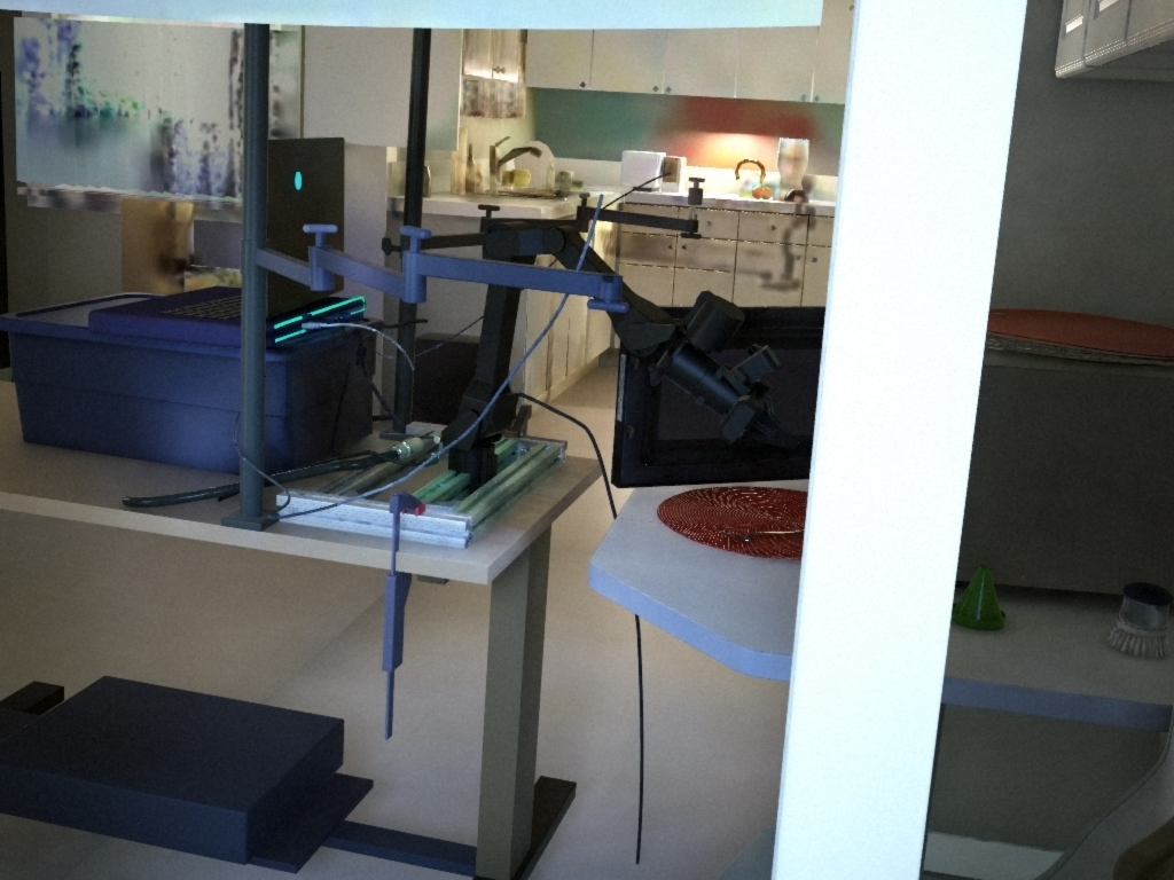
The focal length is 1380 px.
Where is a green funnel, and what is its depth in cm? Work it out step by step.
Location: (981, 588)
Opposite edges: (976, 630), (985, 566)
Span in pixels = √((985 − 976)² + (630 − 566)²) = 65 px
True span ≈ 7.8 cm
Depth = focal length × true span ÷ span in pixels = 1380 × 7.8 ÷ 65 = 165.6 cm
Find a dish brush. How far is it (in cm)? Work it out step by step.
Location: (1151, 604)
Opposite edges: (1137, 655), (1142, 582)
Span in pixels = √((1142 − 1137)² + (655 − 582)²) = 73 px
True span ≈ 8.7 cm
Depth = focal length × true span ÷ span in pixels = 1380 × 8.7 ÷ 73 = 164.5 cm
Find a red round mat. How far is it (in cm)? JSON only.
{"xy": [1051, 325], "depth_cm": 202.9}
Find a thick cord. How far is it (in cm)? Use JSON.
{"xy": [161, 500], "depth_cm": 187.8}
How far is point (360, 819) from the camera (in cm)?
257.2
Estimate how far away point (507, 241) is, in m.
1.933
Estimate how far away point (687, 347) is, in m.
1.855
